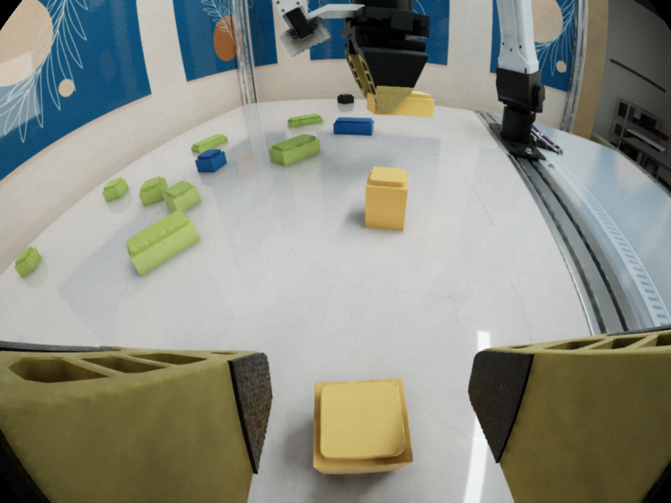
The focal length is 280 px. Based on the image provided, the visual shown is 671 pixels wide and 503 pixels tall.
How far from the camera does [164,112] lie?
0.537 metres

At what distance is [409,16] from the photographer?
15.9 cm

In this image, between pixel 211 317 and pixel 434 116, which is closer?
pixel 211 317

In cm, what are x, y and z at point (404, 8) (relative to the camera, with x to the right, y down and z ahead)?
(6.1, -21.3, 17.1)

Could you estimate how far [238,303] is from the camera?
17.2 centimetres

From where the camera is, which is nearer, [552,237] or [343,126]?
[552,237]

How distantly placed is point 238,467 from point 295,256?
6.74 inches

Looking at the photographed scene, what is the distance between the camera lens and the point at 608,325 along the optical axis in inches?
5.09

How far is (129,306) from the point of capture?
0.169m

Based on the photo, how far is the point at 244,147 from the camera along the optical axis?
16.60 inches

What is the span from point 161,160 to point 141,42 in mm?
327

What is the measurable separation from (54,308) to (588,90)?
52.83 inches

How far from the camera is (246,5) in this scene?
614 millimetres

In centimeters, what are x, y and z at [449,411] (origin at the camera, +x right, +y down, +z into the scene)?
(5.5, 7.8, 11.2)

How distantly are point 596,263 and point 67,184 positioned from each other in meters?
0.799

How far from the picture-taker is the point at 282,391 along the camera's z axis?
12.6cm

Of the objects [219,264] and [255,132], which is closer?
[219,264]
